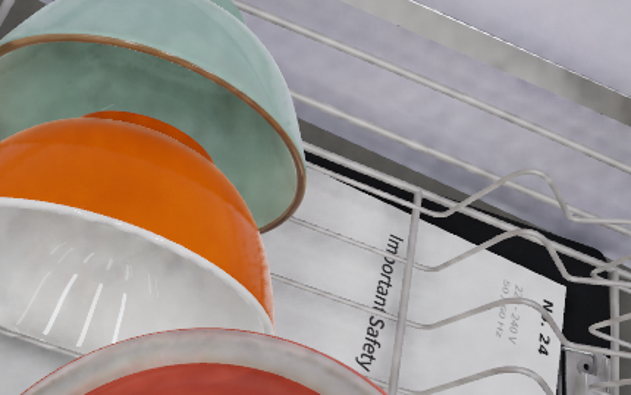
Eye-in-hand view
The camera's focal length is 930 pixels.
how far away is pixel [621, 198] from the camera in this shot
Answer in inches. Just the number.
18.5
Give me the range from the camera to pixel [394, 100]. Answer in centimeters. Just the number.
44.8
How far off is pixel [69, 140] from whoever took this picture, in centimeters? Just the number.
26.4
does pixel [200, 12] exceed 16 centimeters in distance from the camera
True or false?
true
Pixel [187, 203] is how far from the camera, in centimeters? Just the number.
26.0
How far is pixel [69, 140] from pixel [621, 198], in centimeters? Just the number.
30.3
